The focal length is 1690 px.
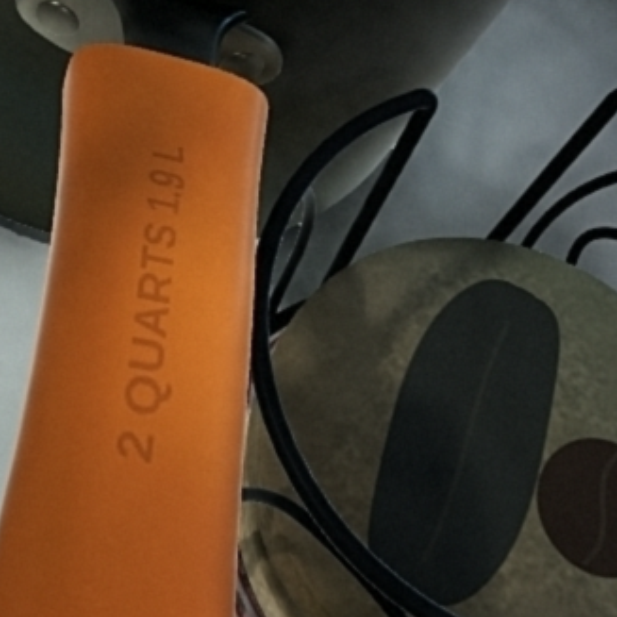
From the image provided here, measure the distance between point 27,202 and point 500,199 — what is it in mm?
117

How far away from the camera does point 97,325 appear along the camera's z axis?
18.2 centimetres

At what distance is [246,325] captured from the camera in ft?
0.62

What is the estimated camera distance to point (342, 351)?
315 millimetres

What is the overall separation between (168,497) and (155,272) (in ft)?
0.10

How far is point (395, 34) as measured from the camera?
0.966ft

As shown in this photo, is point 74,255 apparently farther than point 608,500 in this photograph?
No

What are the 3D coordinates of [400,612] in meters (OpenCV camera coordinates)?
(0.014, 0.045, 0.251)

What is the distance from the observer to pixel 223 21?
0.27 m

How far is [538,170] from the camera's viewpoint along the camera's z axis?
406 millimetres

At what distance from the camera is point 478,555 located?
0.30 meters

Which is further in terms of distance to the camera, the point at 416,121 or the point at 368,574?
the point at 416,121

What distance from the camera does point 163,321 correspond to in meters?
0.18

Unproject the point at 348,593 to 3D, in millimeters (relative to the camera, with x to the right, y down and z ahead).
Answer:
(7, 49, 291)

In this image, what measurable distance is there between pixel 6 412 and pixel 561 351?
4.32 inches

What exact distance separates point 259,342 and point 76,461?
0.09 metres

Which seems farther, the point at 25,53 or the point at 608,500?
the point at 608,500

